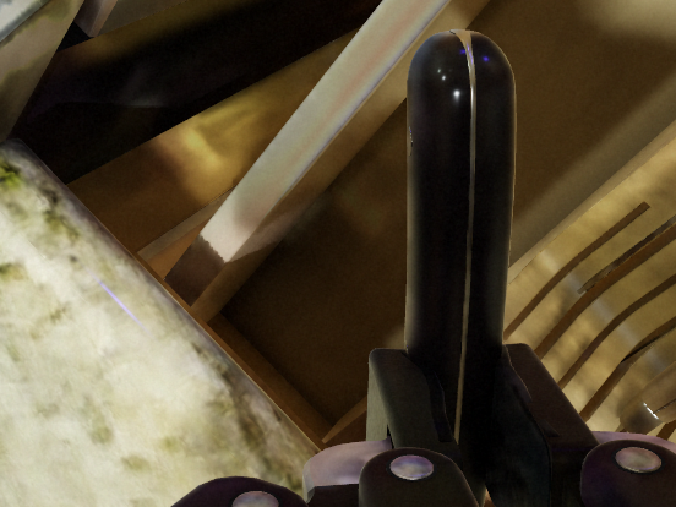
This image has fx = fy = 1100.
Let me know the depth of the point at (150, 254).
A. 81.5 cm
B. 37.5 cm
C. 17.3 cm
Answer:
B.
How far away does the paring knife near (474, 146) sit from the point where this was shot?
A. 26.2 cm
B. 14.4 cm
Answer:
B.
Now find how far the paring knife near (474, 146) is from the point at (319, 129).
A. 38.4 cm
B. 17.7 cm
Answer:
B.
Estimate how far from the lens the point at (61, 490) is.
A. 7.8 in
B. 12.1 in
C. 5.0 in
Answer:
B.
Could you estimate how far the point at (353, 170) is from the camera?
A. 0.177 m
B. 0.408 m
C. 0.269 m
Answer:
B.
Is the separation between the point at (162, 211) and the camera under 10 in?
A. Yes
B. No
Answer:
B.
